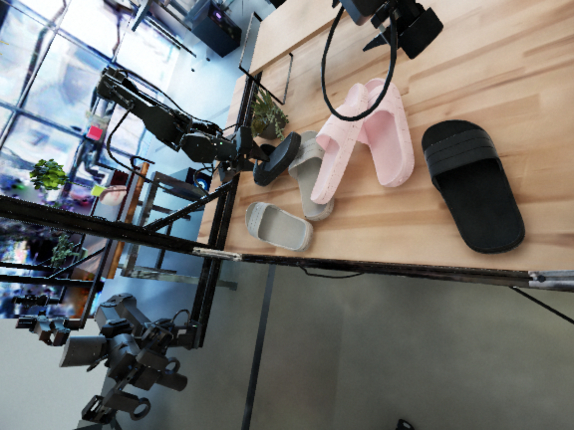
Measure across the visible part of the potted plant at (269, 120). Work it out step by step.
Real span ~ 13.0 cm
Edges: (269, 94), (269, 140)
Span in the image = 140 - 94 = 46 px
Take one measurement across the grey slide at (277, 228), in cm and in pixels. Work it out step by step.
Real span ~ 8.9 cm
Edges: (272, 244), (283, 211)
Span in the image = sqrt((283 - 272)**2 + (244 - 211)**2) = 35 px
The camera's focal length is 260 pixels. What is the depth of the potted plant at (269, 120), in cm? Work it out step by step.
Distance from the camera = focal length * real span / span in the image = 260 * 13.0 / 46 = 73.5 cm
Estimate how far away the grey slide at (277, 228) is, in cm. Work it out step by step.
Distance from the camera = focal length * real span / span in the image = 260 * 8.9 / 35 = 66.1 cm
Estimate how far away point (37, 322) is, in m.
1.436
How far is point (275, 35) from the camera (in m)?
0.701
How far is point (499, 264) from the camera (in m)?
0.369
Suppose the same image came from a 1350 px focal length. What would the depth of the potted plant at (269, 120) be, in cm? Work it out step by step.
Distance from the camera = focal length * real span / span in the image = 1350 * 13.0 / 46 = 381.5 cm
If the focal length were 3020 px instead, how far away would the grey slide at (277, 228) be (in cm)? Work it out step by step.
Distance from the camera = focal length * real span / span in the image = 3020 * 8.9 / 35 = 767.9 cm
